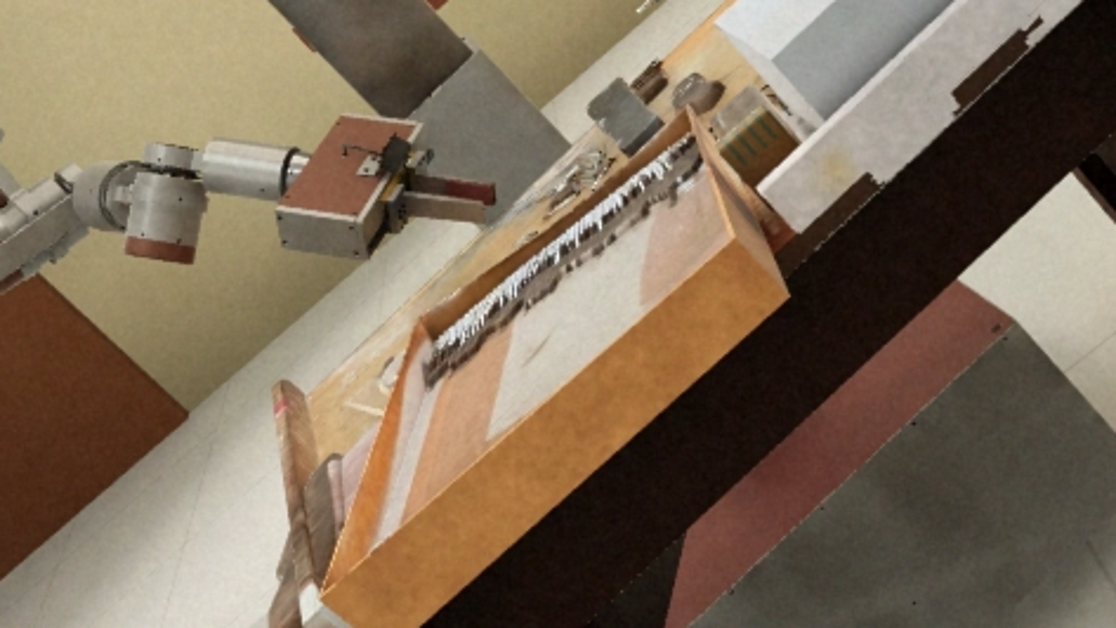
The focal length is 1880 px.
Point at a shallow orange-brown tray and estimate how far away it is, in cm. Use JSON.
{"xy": [558, 419], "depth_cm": 118.6}
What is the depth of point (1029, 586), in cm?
207.5
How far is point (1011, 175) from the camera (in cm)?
130.1
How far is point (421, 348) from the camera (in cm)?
147.1
